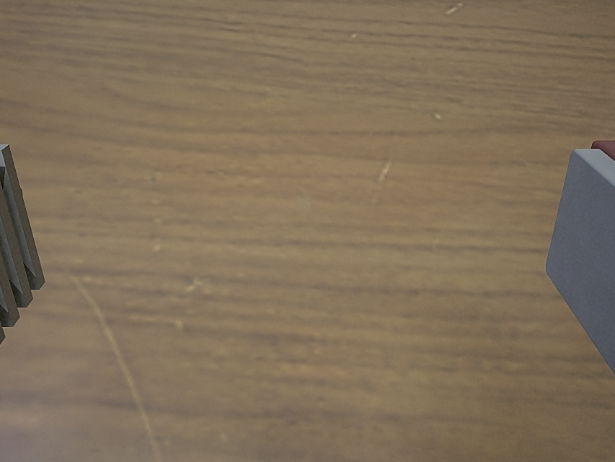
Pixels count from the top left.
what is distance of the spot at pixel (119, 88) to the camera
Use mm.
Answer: Approximately 189 mm.
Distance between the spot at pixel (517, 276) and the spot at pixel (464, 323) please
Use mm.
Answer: It's about 22 mm.
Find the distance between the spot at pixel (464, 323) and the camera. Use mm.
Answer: The camera is 155 mm from the spot at pixel (464, 323).
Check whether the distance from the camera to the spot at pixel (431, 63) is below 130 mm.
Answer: no
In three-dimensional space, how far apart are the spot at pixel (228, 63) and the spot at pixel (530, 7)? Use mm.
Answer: Just about 119 mm.
